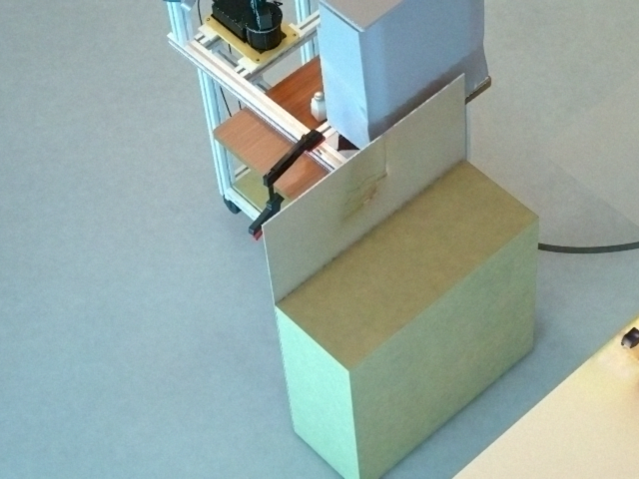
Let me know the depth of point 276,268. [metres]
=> roughly 4.17 metres
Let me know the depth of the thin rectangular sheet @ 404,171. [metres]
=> roughly 4.31 metres
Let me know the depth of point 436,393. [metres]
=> roughly 4.56 metres
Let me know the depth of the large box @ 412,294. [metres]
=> roughly 4.25 metres
